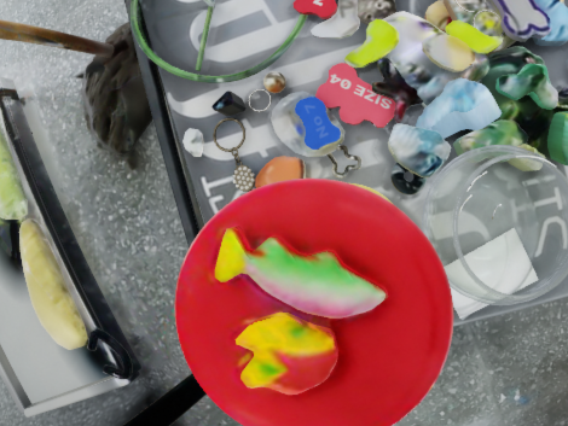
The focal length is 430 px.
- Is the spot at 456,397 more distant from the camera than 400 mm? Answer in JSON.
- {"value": true}
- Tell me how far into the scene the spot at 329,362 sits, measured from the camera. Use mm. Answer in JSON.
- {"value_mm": 114}
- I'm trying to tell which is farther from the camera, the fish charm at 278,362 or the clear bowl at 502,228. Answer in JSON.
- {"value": "clear bowl"}
